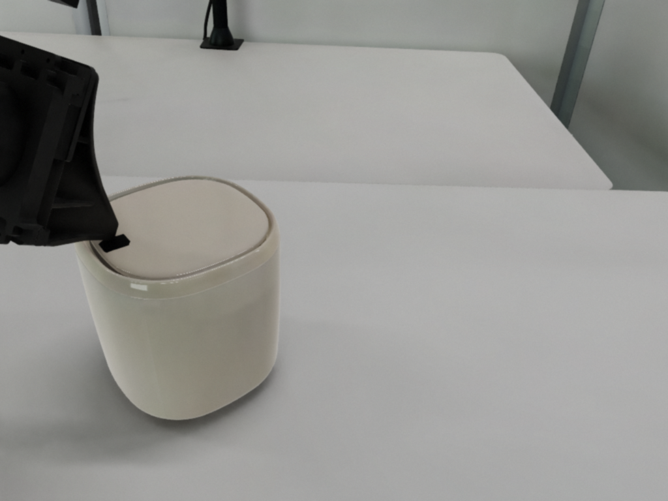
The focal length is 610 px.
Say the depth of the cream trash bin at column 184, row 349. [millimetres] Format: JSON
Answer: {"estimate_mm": 404}
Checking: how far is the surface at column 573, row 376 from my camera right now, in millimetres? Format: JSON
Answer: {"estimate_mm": 517}
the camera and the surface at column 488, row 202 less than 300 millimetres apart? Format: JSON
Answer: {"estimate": false}
